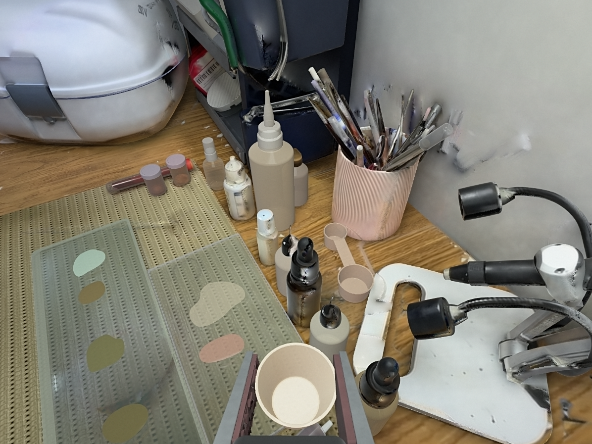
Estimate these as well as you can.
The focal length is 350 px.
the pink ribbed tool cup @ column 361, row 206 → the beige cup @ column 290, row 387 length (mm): 206
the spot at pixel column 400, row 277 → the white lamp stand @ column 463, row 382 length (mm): 104
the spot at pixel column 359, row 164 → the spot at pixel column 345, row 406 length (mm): 221
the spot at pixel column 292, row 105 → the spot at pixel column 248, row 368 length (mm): 324
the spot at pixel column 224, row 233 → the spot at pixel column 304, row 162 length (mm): 132
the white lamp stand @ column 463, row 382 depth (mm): 267
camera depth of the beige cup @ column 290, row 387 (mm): 182
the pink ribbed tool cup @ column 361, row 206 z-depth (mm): 347
